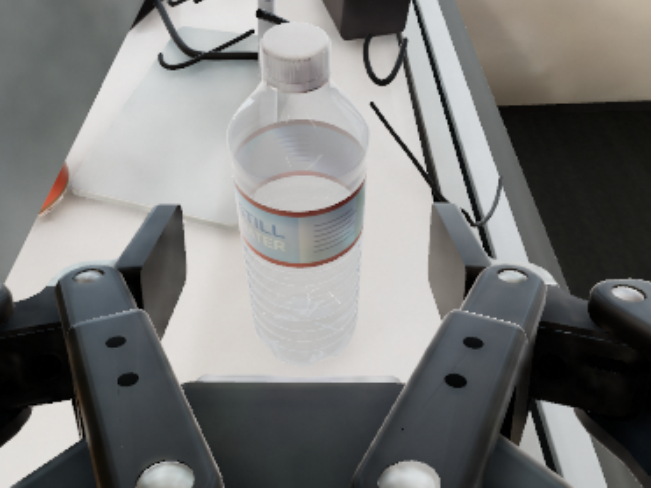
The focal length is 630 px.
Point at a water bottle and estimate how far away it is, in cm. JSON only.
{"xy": [314, 185], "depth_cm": 24.9}
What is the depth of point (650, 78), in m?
1.695
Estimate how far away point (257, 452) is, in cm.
7.7
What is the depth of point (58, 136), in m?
0.317
